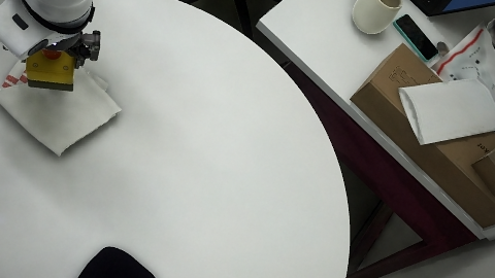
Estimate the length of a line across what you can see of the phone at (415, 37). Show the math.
Actual size: about 14.4 cm
Endpoints: (399, 18), (433, 58)
Apparent size = sqrt((433 - 399)^2 + (58 - 18)^2) = 52 px
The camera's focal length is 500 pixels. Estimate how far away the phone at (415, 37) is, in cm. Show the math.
Depth = focal length * actual size / apparent size = 500 * 14.4 / 52 = 138.5 cm
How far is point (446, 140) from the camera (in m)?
1.153
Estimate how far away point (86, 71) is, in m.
0.966
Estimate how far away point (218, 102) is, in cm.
106.3
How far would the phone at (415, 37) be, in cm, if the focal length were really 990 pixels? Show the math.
Depth = focal length * actual size / apparent size = 990 * 14.4 / 52 = 274.2 cm
